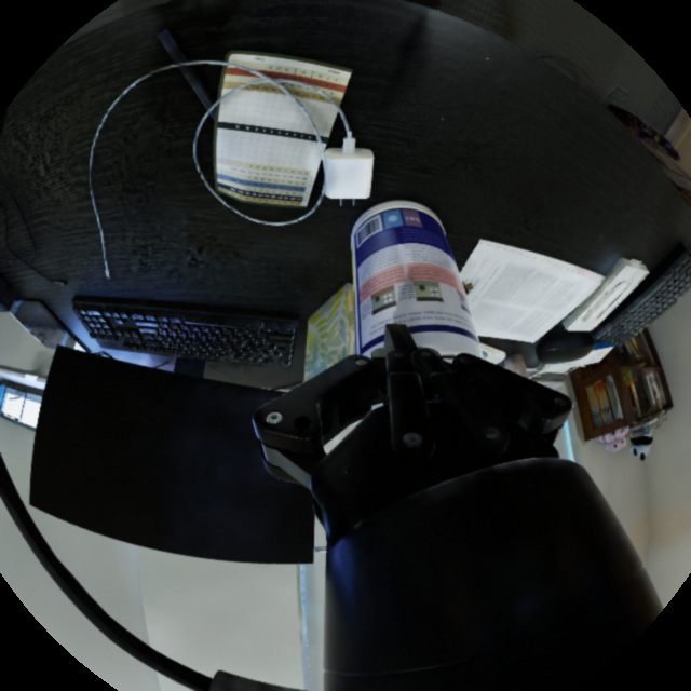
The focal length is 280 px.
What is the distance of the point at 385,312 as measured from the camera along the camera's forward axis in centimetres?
20.6

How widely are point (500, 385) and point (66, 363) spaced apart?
61.9cm

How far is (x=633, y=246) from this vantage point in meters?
0.27

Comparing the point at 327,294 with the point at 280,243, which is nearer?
the point at 280,243

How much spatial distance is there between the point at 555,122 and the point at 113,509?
758 mm

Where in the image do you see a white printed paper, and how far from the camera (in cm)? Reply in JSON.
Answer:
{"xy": [507, 285], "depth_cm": 38.1}

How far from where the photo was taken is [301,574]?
0.66 meters

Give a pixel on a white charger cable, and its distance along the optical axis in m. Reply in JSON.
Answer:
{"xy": [268, 80], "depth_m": 0.139}

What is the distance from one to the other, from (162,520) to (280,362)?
362mm

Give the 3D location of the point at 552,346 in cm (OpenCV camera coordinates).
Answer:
(44.9, 0.1, 50.6)

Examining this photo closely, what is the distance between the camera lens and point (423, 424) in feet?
0.26

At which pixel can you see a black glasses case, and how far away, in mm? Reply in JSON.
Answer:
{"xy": [566, 347], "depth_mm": 500}

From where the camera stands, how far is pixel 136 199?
231 mm

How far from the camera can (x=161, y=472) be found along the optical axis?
35.9 cm

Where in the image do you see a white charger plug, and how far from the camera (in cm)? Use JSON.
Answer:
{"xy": [352, 184], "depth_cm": 22.4}

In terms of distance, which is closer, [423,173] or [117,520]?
[423,173]

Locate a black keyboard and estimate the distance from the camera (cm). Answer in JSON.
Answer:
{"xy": [236, 344], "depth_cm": 46.2}

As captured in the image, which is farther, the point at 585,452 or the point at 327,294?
the point at 585,452

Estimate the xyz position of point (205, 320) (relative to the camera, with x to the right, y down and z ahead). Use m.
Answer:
(-0.217, -0.039, 0.405)

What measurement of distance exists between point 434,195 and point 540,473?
11.43 inches

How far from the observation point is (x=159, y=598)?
0.47 metres

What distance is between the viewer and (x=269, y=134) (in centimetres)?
18.8
